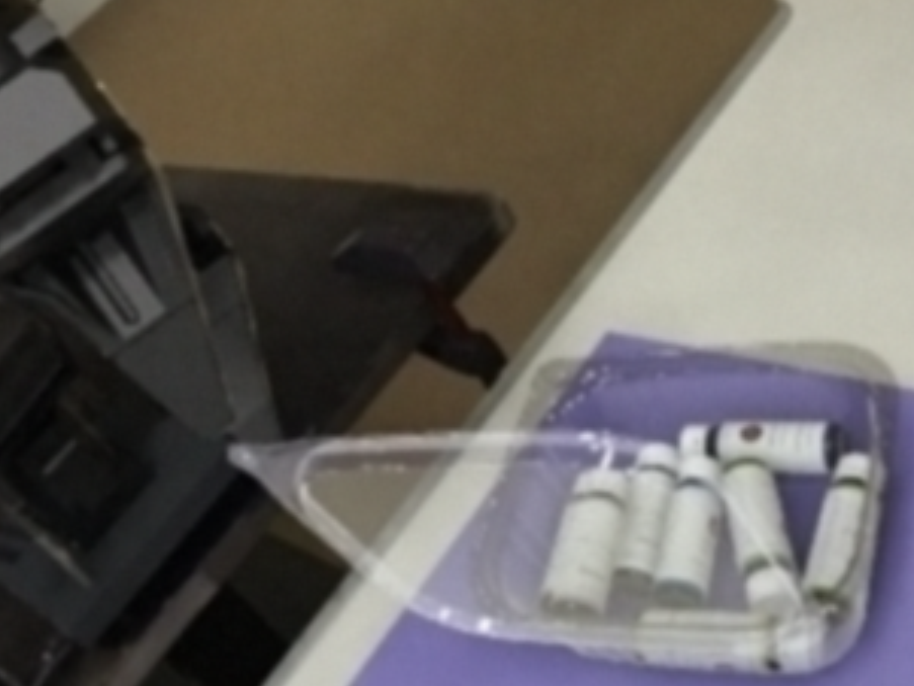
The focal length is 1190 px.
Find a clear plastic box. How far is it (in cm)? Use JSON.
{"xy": [514, 544], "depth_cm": 40.6}
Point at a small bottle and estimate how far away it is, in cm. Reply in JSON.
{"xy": [818, 456], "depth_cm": 54.7}
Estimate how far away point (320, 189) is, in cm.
97.7
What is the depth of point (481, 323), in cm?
200.1
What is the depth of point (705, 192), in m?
0.759
